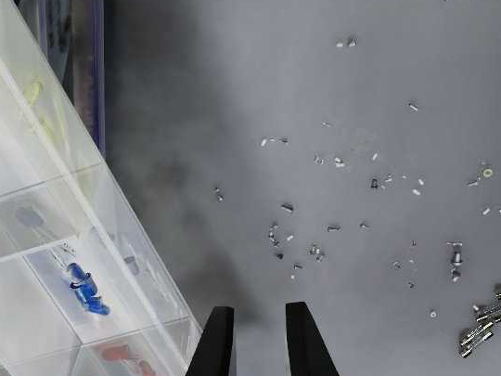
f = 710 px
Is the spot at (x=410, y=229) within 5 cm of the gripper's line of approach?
no
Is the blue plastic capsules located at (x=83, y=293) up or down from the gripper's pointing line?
down
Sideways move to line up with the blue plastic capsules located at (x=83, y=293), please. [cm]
6.1 cm left
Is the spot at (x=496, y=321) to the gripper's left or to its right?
right
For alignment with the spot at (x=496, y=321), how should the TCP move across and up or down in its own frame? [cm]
11.5 cm right; 9.8 cm down
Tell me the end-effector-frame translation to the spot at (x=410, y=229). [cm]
6.8 cm right; 4.7 cm down; 15.4 cm forward
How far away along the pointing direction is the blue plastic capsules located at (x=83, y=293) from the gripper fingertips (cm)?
6.9 cm
